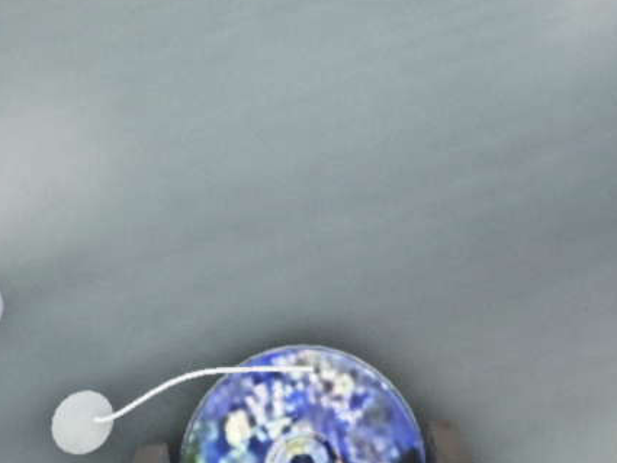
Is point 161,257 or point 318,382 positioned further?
point 161,257

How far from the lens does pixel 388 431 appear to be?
164 millimetres

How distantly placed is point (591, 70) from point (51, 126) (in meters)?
0.189

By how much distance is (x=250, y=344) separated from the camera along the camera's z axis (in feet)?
0.623

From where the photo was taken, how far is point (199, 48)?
221mm

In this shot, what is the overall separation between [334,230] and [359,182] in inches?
0.74

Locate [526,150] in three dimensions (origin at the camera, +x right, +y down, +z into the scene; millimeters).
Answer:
(74, -28, 212)

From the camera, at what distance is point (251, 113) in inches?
8.41

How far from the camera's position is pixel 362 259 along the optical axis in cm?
19.9

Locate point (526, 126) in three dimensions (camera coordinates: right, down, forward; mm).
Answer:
(75, -36, 215)

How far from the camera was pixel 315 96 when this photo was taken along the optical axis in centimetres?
21.6

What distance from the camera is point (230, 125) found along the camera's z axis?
0.212 meters

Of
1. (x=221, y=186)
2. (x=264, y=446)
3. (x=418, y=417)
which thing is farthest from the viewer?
(x=221, y=186)

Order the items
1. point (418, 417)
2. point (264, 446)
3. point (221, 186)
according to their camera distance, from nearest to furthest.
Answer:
point (264, 446) < point (418, 417) < point (221, 186)

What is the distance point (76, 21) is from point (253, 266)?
11.1cm

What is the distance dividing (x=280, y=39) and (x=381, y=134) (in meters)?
0.050

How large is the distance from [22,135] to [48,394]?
0.283ft

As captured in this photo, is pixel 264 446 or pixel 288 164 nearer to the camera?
pixel 264 446

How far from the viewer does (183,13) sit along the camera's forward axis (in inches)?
8.86

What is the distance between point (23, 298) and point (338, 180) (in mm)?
106

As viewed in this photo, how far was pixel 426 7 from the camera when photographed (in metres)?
0.229

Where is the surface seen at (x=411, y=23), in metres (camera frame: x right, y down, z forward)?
(0.037, -0.075, 0.226)

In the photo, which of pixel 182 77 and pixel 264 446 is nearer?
pixel 264 446
